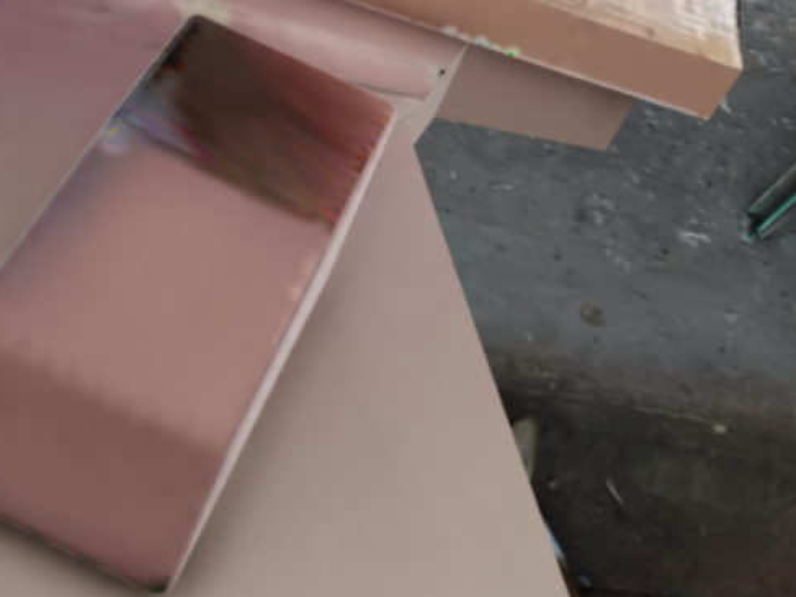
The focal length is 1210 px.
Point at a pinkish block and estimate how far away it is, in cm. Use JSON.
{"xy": [146, 249], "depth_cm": 19.6}
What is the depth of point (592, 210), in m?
1.590
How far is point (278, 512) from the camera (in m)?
0.234
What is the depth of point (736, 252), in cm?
161.5
